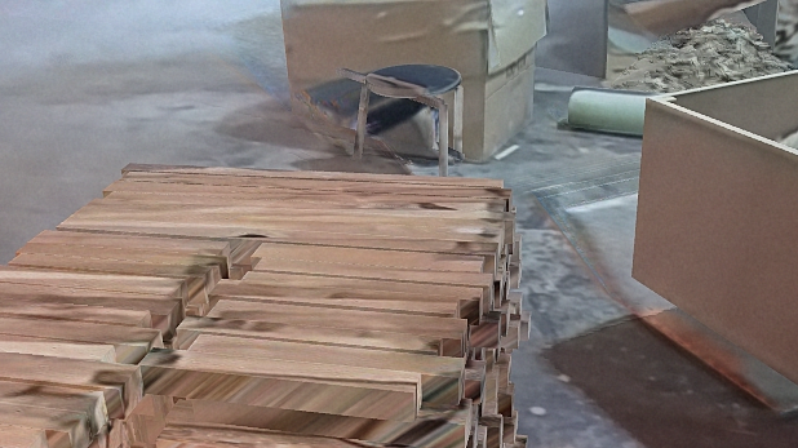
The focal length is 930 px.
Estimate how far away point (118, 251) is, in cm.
92.3
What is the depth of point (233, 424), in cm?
74.7
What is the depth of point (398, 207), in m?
0.991
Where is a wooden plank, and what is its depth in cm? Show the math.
Position in the image: (230, 372)
Opposite edges: (140, 368), (422, 398)
Apparent size = √((422 - 140)² + (398 - 368)²) = 284 px
Physical size ≈ 22.5 cm
Distance from the camera = focal length × physical size / apparent size = 930 × 22.5 / 284 = 73.7 cm
